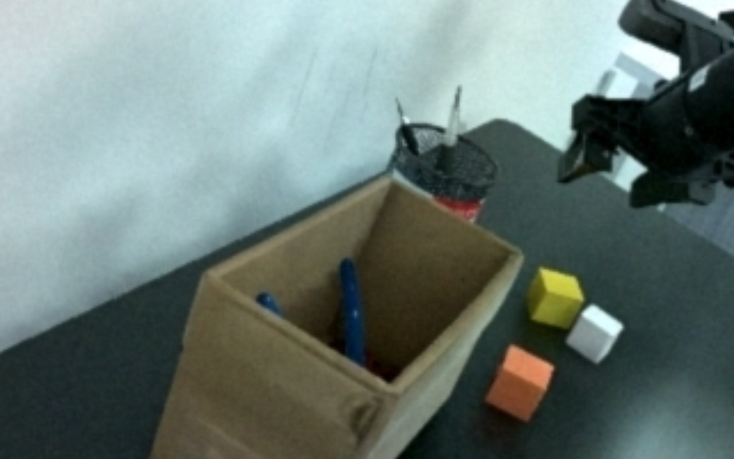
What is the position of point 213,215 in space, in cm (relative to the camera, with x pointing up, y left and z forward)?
(1.0, 11.4, 79.6)

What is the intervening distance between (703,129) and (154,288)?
1.229 ft

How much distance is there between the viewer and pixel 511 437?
27.13 inches

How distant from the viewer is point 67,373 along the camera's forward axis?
23.80 inches

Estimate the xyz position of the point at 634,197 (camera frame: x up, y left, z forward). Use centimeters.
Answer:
(2.5, -20.8, 76.0)

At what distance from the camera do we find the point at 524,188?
104.5 centimetres

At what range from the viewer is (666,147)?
0.649m

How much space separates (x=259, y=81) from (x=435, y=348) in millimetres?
304

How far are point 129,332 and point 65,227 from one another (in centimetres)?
7.4

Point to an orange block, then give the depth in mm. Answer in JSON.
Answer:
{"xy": [504, 391], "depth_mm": 706}

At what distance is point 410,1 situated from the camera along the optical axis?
874mm

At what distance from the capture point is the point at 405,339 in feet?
2.246

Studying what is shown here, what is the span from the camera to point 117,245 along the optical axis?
705mm

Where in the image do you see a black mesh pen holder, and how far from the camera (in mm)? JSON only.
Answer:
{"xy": [469, 208], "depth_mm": 787}

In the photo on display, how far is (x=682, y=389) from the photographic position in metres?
0.820
